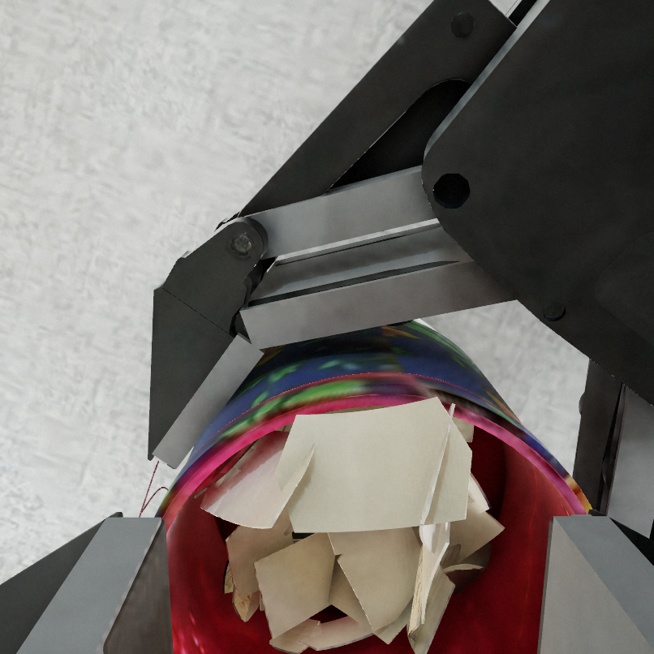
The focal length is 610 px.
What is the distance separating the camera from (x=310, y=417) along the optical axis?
0.290 ft

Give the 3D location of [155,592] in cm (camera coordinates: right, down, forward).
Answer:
(-1.8, 2.8, 6.3)

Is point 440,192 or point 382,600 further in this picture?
point 382,600

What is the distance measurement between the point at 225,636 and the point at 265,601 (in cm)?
1.1

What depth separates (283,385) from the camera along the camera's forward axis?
103mm

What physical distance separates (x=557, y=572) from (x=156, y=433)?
84mm

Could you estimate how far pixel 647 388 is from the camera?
0.087m

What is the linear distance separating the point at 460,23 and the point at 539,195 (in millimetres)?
29

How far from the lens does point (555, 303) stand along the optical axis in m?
0.085

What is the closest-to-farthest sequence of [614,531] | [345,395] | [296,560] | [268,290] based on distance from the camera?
[614,531] → [345,395] → [268,290] → [296,560]

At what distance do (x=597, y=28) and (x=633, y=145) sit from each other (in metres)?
0.014

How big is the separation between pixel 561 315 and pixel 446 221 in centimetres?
2.1

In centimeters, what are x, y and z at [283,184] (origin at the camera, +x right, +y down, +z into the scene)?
(-0.7, -2.4, 10.2)

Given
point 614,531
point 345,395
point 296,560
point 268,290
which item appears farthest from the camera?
point 296,560

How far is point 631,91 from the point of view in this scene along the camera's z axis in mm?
72

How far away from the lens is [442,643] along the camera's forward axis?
14.0cm

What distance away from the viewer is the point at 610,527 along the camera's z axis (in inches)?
2.56

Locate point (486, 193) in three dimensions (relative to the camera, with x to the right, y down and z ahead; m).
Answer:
(0.021, -0.017, 0.080)

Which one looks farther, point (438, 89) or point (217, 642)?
point (217, 642)

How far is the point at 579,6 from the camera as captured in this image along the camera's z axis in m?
0.069

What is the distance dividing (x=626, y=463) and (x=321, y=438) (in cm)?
5.8

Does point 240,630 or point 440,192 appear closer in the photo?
point 440,192

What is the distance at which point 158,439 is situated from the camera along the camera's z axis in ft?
0.408
